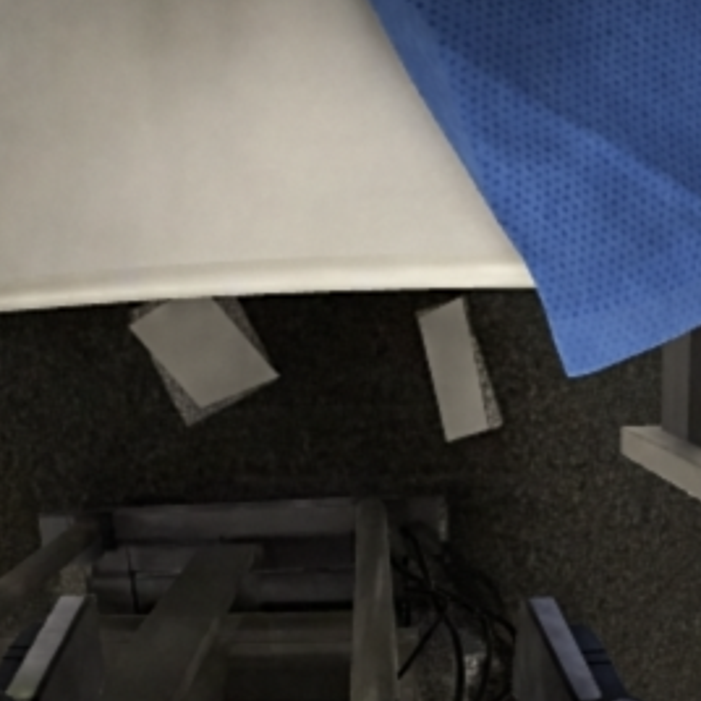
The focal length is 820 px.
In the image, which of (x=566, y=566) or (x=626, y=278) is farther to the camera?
(x=566, y=566)

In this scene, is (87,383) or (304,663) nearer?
(304,663)

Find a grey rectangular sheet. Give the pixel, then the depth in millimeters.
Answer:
[200, 367], 1200 millimeters

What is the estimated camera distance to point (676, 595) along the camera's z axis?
1.191 m

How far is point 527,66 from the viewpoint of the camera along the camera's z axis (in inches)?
10.60

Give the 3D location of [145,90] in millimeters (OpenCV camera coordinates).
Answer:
(-75, -99, 289)

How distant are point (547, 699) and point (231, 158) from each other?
220mm

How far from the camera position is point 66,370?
1213 mm

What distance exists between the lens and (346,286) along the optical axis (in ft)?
0.972

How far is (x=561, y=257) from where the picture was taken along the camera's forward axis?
28.2cm

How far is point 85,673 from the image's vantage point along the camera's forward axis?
5.53 inches

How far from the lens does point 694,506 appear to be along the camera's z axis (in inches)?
46.48

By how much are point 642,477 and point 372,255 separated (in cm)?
101.8

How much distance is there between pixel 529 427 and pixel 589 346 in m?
0.922

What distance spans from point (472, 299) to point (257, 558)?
19.60 inches

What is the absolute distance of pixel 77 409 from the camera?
3.990 ft

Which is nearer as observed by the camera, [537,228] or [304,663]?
[537,228]

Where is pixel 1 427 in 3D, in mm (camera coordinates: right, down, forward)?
(-561, 114, 1224)
